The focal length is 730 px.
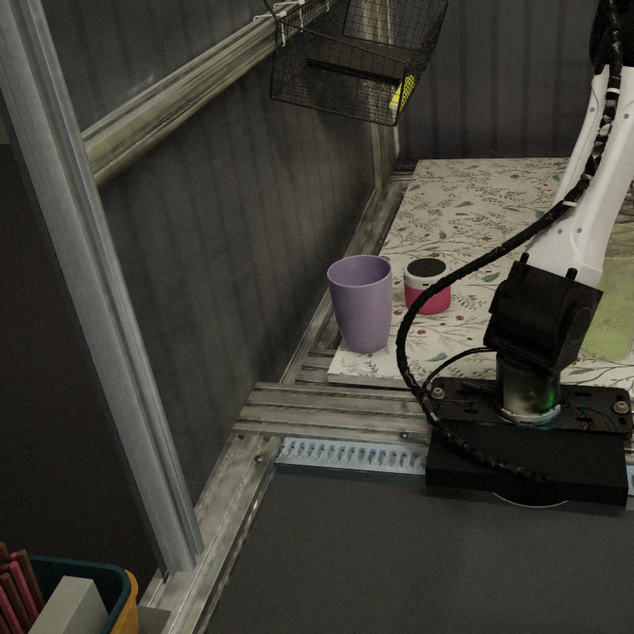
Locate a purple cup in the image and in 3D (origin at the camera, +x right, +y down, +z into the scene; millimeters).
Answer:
(355, 308), at (45, -10, 852)

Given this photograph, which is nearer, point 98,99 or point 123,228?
point 98,99

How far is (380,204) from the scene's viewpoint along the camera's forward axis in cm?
133.7

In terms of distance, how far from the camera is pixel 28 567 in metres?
0.544

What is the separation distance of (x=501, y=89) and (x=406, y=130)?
196 mm

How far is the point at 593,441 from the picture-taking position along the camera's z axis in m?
0.695

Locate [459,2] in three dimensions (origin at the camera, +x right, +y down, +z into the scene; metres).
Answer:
(0.254, -0.561, 1.297)

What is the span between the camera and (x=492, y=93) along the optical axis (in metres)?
1.369

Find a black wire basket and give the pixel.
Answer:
[416,49]

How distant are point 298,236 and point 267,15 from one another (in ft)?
0.987

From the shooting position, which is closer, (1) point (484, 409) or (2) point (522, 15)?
(1) point (484, 409)

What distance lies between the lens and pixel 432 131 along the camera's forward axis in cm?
143.6

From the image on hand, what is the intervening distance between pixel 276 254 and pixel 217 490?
32.5 cm

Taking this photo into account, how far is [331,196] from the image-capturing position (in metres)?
1.152

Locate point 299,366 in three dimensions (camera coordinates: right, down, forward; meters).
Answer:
(-0.024, 0.067, 0.989)

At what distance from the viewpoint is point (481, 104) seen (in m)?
1.384

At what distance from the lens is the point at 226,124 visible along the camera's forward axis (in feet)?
2.527

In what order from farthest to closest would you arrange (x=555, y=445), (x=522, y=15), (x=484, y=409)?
(x=522, y=15)
(x=484, y=409)
(x=555, y=445)

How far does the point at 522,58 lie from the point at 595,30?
2.275 feet
